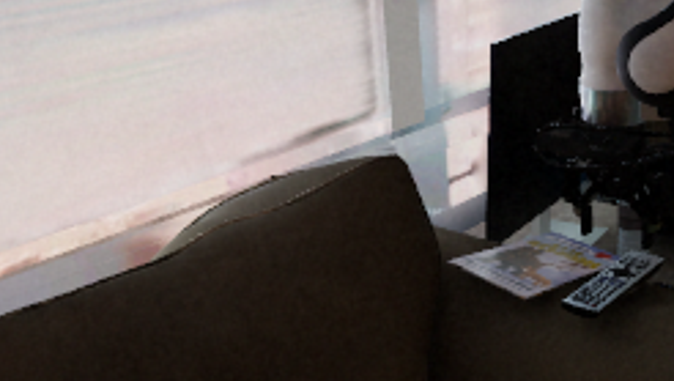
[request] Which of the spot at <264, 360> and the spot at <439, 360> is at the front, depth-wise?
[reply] the spot at <264, 360>
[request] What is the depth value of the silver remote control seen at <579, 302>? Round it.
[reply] 113 cm
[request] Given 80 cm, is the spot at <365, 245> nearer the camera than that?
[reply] no
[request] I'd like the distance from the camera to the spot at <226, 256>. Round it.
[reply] 111 cm
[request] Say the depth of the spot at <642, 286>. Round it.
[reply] 122 cm
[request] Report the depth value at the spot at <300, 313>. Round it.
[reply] 113 cm
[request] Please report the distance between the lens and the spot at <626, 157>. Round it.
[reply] 100 cm
